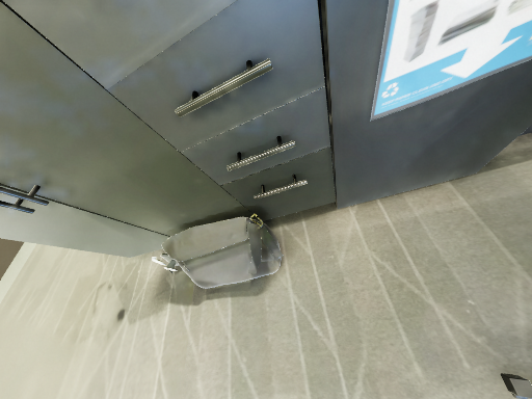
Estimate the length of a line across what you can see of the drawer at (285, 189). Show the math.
Physical span ~ 30.4 cm
Edges: (244, 205), (333, 173)
Span in pixels = sqrt((333 - 244)**2 + (205 - 173)**2) = 95 px
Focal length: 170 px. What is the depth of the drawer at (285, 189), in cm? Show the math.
Distance = focal length * physical span / span in pixels = 170 * 30.4 / 95 = 54.4 cm
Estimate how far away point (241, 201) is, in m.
0.56
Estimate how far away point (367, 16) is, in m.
0.21
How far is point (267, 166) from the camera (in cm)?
42.7
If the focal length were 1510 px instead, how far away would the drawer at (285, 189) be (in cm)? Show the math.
Distance = focal length * physical span / span in pixels = 1510 * 30.4 / 95 = 483.2 cm
